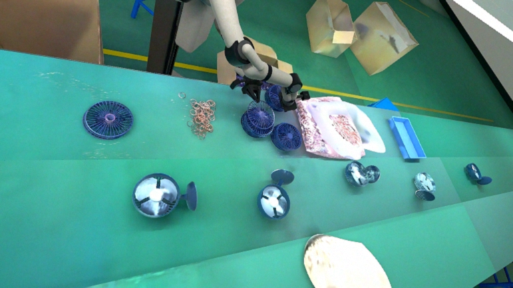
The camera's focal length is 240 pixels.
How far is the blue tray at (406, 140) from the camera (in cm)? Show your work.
Actual size: about 33.5 cm
Edge pixels: (396, 116), (415, 158)
Size in pixels = sqrt((415 - 396)^2 + (158 - 116)^2) = 46 px
Depth = focal length * actual size / size in pixels = 240 * 33.5 / 46 = 174.8 cm
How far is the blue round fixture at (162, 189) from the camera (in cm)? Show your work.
Actual size: about 13.8 cm
Edge pixels: (160, 173), (167, 213)
Size in pixels = sqrt((167 - 160)^2 + (213 - 173)^2) = 41 px
Depth = focal length * actual size / size in pixels = 240 * 13.8 / 41 = 80.8 cm
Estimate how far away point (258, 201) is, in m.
0.94
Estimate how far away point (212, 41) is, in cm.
225.7
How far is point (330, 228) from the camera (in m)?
1.11
